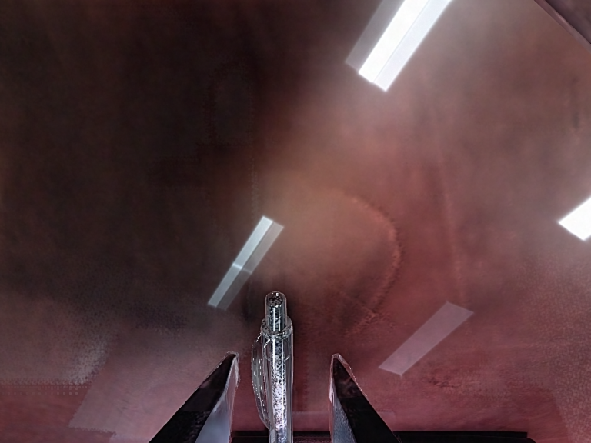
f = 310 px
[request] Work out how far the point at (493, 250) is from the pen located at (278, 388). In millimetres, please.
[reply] 79
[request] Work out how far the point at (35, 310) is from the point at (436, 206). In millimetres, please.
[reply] 133
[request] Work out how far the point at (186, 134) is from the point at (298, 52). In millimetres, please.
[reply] 31
